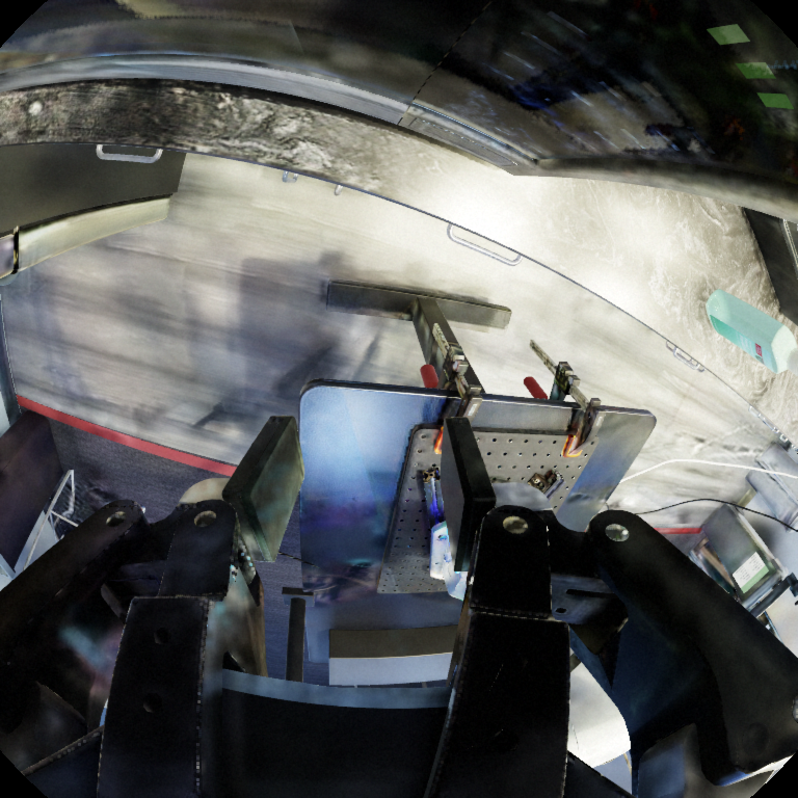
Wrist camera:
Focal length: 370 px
0.4 in forward along the gripper axis — would that still leave it short of pixel x=330, y=1? Return a boolean.
True

Give the end-effector-frame move to pixel x=578, y=90, all three parts. In inches, please.
right 2.6, then up 4.5, then forward 0.9

What is the lateral distance, with direction, from the gripper tips to pixel x=330, y=1, in inches?
left 0.5

